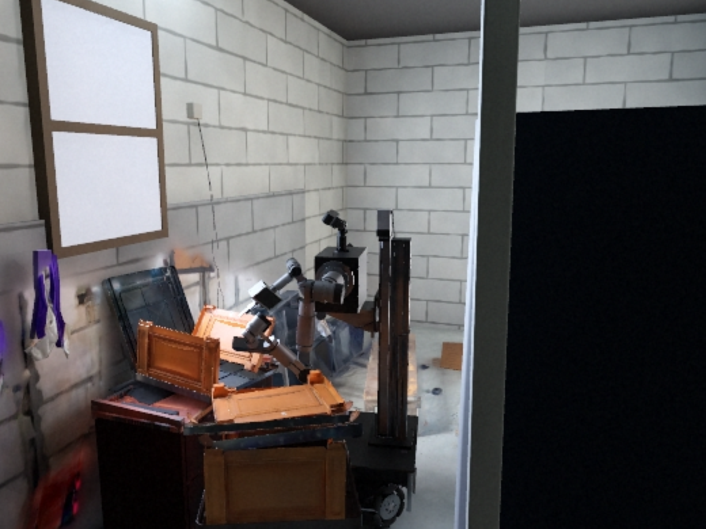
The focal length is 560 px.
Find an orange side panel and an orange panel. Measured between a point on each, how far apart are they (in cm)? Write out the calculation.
Orange side panel: pixel (192, 369), depth: about 211.6 cm
Orange panel: pixel (279, 408), depth: about 171.5 cm
Gap across the image: about 37.0 cm
Depth gap = 211.6 - 171.5 = 40.1 cm
Total distance = sqrt(gap across the image^2 + depth gap^2) = sqrt(37.0^2 + 40.1^2) = 54.6 cm
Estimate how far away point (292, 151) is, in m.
4.099
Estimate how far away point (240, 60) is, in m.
3.331
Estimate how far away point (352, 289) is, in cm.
224.3
